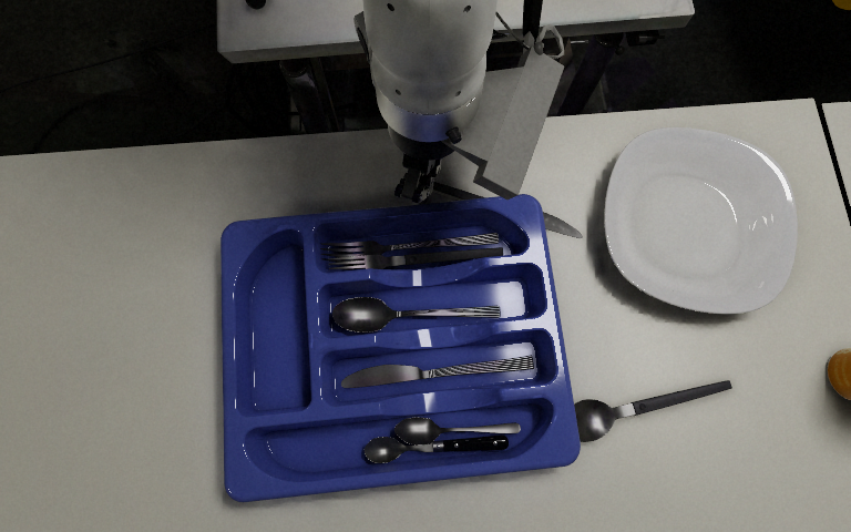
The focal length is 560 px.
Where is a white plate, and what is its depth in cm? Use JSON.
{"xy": [662, 194], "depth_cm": 65.3}
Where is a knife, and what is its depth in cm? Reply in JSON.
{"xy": [366, 376], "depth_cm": 59.7}
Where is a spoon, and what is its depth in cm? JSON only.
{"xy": [367, 318], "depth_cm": 61.4}
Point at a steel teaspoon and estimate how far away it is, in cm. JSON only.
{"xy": [412, 435], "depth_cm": 57.9}
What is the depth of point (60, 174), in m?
0.655
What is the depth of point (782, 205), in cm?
61.8
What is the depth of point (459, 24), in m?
0.328
